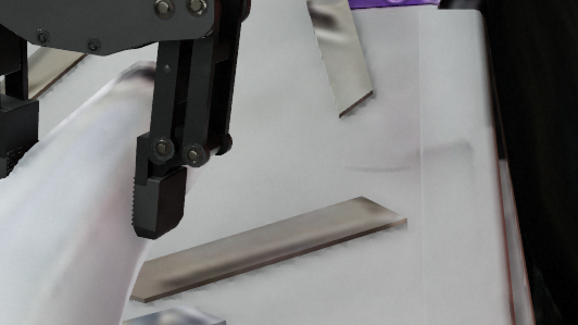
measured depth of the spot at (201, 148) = 15.2 inches
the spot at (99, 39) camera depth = 15.2 inches
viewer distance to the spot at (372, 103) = 22.2 inches
